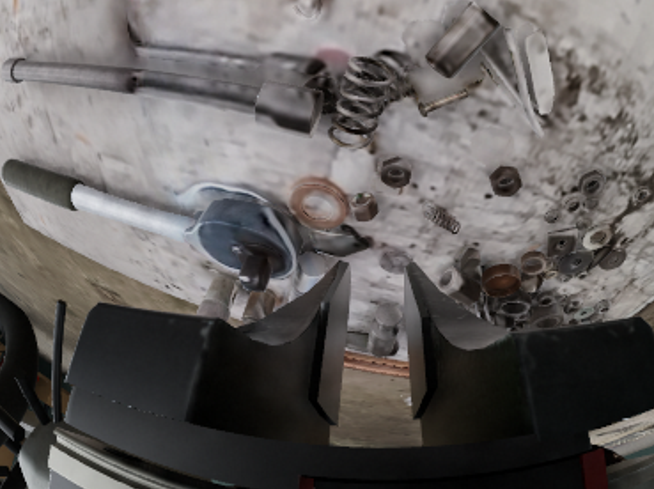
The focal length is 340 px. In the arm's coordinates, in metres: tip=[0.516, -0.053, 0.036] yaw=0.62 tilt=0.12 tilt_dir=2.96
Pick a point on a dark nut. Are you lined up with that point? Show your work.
Dark nut: at (403, 179)
Where the gripper would land: (383, 198)
Error right in the picture ≈ 0.009 m
Error up in the picture ≈ 0.017 m
Picture right, in the arm's axes = (cos(yaw), sin(yaw)) = (cos(0.62), sin(0.62)) = (0.814, 0.581)
Picture up, in the arm's axes = (-sin(yaw), cos(yaw)) = (-0.581, 0.814)
Move = error right · picture right + error up · picture up = 0.009 · (0.814, 0.581) + 0.017 · (-0.581, 0.814) = (-0.003, 0.019) m
Target = tip + move = (0.516, -0.053) + (-0.003, 0.019) = (0.513, -0.034) m
Length of the move = √((-0.003)² + 0.019²) = 0.019 m
Lined up (within 0.02 m)? 0.019 < 0.02, so yes
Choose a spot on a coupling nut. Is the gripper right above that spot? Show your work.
Coupling nut: at (472, 34)
Where the gripper would land: (383, 198)
Error right in the picture ≈ 0.030 m
Error up in the picture ≈ 0.085 m
Picture right, in the arm's axes = (cos(yaw), sin(yaw)) = (cos(0.62), sin(0.62)) = (0.814, 0.581)
Picture up, in the arm's axes = (-sin(yaw), cos(yaw)) = (-0.581, 0.814)
Move = error right · picture right + error up · picture up = 0.030 · (0.814, 0.581) + 0.085 · (-0.581, 0.814) = (-0.025, 0.087) m
Target = tip + move = (0.516, -0.053) + (-0.025, 0.087) = (0.491, 0.034) m
Length of the move = √((-0.025)² + 0.087²) = 0.091 m
Lined up (within 0.02 m)? 0.091 ≥ 0.02, so no
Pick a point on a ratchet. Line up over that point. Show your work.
Ratchet: at (234, 234)
Where the gripper would land: (383, 198)
Error right in the picture ≈ -0.076 m
Error up in the picture ≈ -0.013 m
Picture right, in the arm's axes = (cos(yaw), sin(yaw)) = (cos(0.62), sin(0.62)) = (0.814, 0.581)
Picture up, in the arm's axes = (-sin(yaw), cos(yaw)) = (-0.581, 0.814)
Move = error right · picture right + error up · picture up = -0.076 · (0.814, 0.581) + (-0.013) · (-0.581, 0.814) = (-0.054, -0.055) m
Target = tip + move = (0.516, -0.053) + (-0.054, -0.055) = (0.462, -0.108) m
Length of the move = √((-0.054)² + (-0.055)²) = 0.077 m
Lined up already (within 0.02 m)? 0.077 ≥ 0.02, so no
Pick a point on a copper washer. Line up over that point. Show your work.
Copper washer: at (318, 225)
Where the gripper would land: (383, 198)
Error right in the picture ≈ -0.035 m
Error up in the picture ≈ -0.020 m
Picture right, in the arm's axes = (cos(yaw), sin(yaw)) = (cos(0.62), sin(0.62)) = (0.814, 0.581)
Picture up, in the arm's axes = (-sin(yaw), cos(yaw)) = (-0.581, 0.814)
Move = error right · picture right + error up · picture up = -0.035 · (0.814, 0.581) + (-0.020) · (-0.581, 0.814) = (-0.017, -0.037) m
Target = tip + move = (0.516, -0.053) + (-0.017, -0.037) = (0.499, -0.090) m
Length of the move = √((-0.017)² + (-0.037)²) = 0.041 m
Lined up already (within 0.02 m)? 0.041 ≥ 0.02, so no
